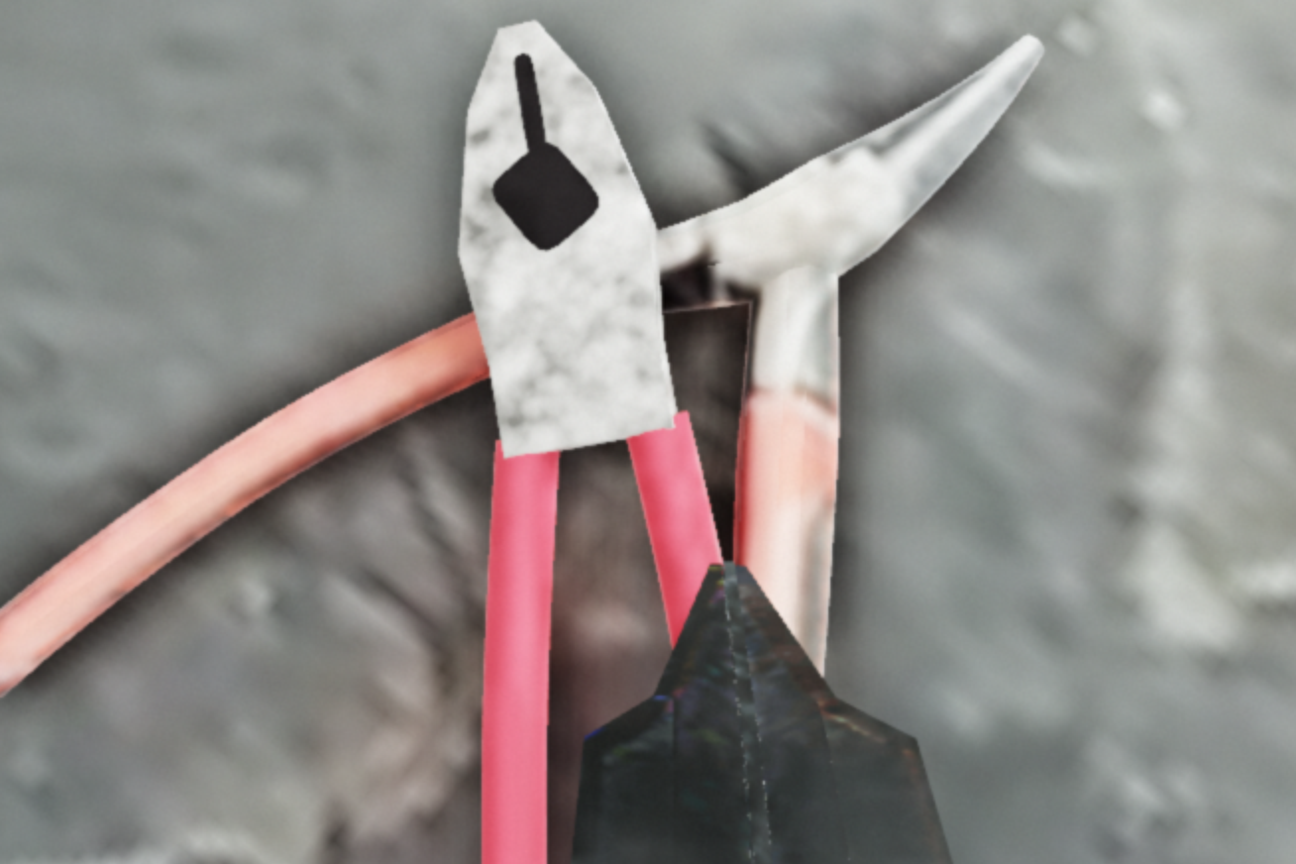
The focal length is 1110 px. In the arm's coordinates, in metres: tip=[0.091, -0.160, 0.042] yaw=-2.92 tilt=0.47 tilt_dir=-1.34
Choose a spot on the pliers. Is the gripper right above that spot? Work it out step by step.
Pliers: at (575, 318)
Going straight down, the gripper lands at: (710, 533)
Gap right in the image ≈ -0.020 m
Gap up in the image ≈ 0.032 m
Image right, in the arm's axes = (cos(yaw), sin(yaw)) = (cos(-2.92), sin(-2.92)) = (-0.976, -0.220)
Image up, in the arm's axes = (-sin(yaw), cos(yaw)) = (0.220, -0.976)
Move = gap right × image right + gap up × image up = -0.020 × (-0.976, -0.220) + 0.032 × (0.220, -0.976) = (0.027, -0.027) m
New position = tip + move = (0.091, -0.160) + (0.027, -0.027) = (0.118, -0.187) m
Length of the move = √(0.027² + (-0.027)²) = 0.038 m
Lined up (within 0.02 m)? 0.038 ≥ 0.02, so no
